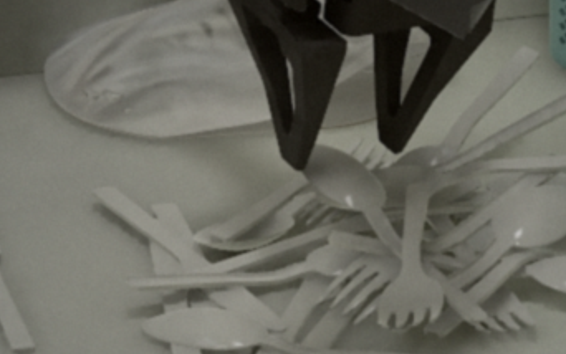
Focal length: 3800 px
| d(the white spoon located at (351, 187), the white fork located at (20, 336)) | 0.16 meters |
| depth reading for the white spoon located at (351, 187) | 1.55 meters |
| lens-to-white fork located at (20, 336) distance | 1.49 meters |
